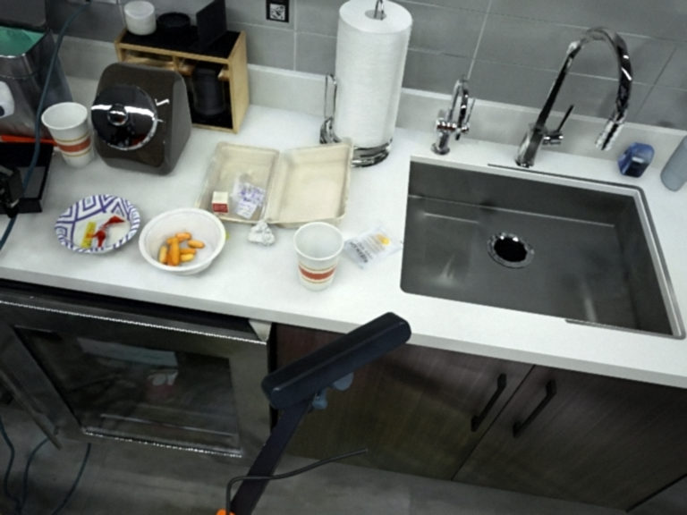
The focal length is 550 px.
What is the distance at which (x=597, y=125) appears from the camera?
131.5cm

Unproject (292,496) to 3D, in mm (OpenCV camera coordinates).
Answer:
(-148, 700, 1624)

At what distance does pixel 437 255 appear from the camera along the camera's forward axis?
1.31 meters

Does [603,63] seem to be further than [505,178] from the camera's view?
No

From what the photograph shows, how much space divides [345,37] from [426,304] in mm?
543

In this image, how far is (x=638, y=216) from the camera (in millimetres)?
1304

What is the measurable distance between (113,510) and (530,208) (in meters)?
1.41

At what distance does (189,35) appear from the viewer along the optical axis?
1.22 m

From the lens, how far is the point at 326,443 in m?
1.49

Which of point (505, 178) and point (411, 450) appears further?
point (411, 450)

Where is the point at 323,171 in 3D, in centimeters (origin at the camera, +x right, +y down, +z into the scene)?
(-4.5, -19.2, 123.6)

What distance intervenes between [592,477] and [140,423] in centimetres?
117.1

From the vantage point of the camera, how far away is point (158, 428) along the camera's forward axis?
145.0 centimetres

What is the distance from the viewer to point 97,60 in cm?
136.1

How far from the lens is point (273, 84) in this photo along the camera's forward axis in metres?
1.35

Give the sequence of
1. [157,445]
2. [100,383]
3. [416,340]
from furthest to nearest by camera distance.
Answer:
1. [157,445]
2. [100,383]
3. [416,340]

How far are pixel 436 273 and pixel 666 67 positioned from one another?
0.67 m
